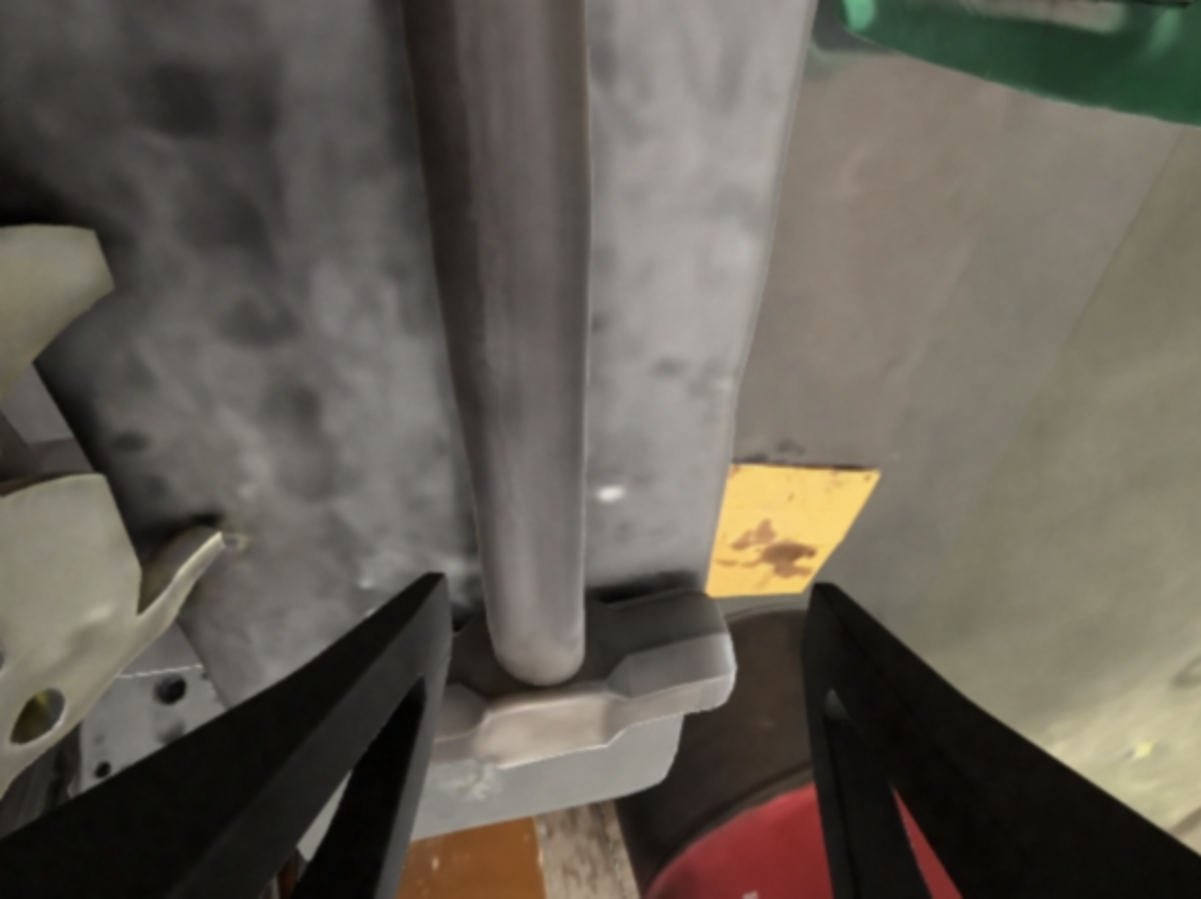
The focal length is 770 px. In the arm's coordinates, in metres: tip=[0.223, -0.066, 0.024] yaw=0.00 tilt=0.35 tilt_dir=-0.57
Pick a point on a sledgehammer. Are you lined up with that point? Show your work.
Sledgehammer: pixel (465, 33)
Spot straight below the gripper: (549, 372)
Offset right in the image ≈ -0.010 m
Offset up in the image ≈ 0.065 m
Image right, in the arm's axes = (cos(yaw), sin(yaw)) = (cos(0.00), sin(0.00)) = (1.000, 0.000)
Image up, in the arm's axes = (-sin(yaw), cos(yaw)) = (0.000, 1.000)
Move = offset right × image right + offset up × image up = -0.010 × (1.000, 0.000) + 0.065 × (0.000, 1.000) = (-0.010, 0.065) m
New position = tip + move = (0.223, -0.066) + (-0.010, 0.065) = (0.213, -0.001) m
Distance to move = √((-0.010)² + 0.065²) = 0.066 m
Lined up (within 0.02 m)? 0.066 ≥ 0.02, so no
